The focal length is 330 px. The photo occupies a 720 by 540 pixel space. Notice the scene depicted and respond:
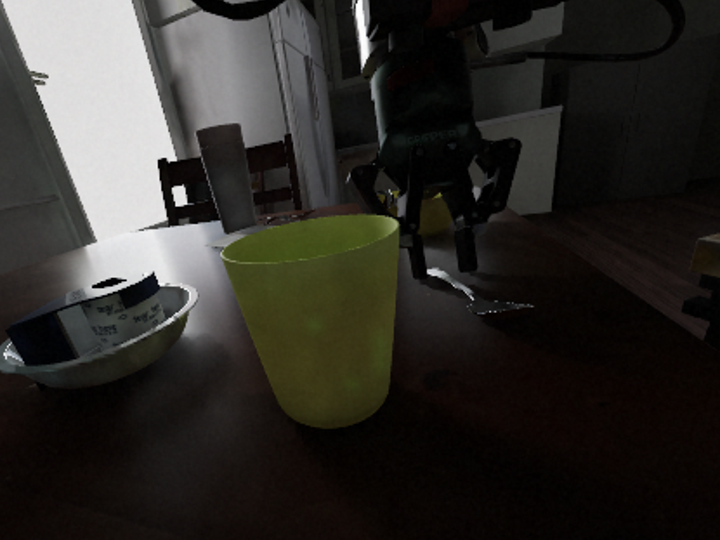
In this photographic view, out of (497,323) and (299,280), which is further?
(497,323)

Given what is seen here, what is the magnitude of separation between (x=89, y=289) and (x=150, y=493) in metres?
0.156

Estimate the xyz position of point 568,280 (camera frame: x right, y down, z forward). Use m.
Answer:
(0.142, 0.011, 0.285)

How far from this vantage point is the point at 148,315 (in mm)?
205

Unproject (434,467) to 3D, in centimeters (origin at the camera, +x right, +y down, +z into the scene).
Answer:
(2.5, 7.6, 13.0)

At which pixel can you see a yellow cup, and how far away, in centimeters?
(320, 287), 11.3 centimeters

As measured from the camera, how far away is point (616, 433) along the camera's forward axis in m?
0.147

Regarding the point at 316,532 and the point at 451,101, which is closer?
the point at 316,532

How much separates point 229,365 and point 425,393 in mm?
119

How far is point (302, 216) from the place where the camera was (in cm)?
70.2

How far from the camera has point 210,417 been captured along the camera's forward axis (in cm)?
15.5

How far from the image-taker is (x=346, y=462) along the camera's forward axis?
131 millimetres

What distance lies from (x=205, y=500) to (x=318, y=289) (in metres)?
0.094

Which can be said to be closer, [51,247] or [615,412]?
[615,412]

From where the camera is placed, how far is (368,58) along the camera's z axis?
28.7 cm

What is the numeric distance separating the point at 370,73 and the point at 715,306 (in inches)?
13.80

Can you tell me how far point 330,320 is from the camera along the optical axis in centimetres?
11.9

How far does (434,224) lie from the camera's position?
0.430 meters
